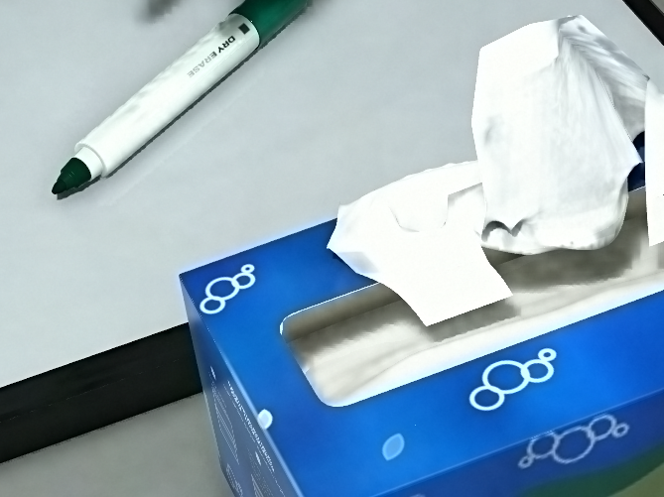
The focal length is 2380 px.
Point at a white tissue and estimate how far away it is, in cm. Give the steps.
Pixel: (561, 102)
Edge pixels: (429, 277), (630, 58)
Span in pixels = sqrt((630 - 429)**2 + (277 - 58)**2) = 297 px
Real span ~ 9.7 cm
Distance from the camera = focal length * real span / span in pixels = 2380 * 9.7 / 297 = 77.7 cm
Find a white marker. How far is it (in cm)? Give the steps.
Pixel: (240, 36)
Edge pixels: (138, 91), (166, 125)
Span in pixels = sqrt((166 - 138)**2 + (125 - 91)**2) = 44 px
Real span ~ 1.8 cm
Distance from the camera = focal length * real span / span in pixels = 2380 * 1.8 / 44 = 97.4 cm
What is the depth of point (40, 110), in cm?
101.0
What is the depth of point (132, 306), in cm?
89.8
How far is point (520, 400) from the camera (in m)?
0.72
